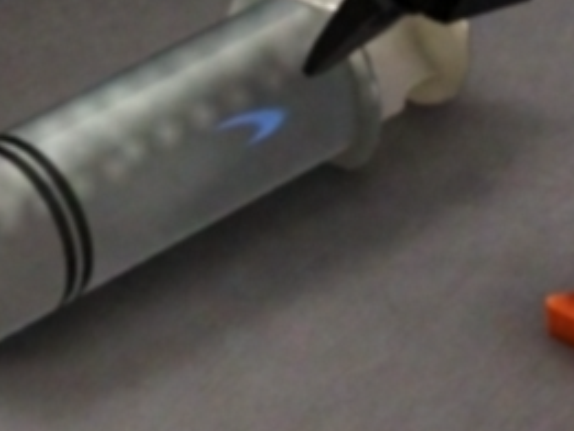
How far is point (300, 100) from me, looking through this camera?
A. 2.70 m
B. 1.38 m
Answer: B.
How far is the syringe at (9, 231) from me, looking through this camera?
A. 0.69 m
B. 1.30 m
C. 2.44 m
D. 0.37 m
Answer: B.
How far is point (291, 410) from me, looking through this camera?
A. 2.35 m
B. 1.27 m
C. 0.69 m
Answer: B.
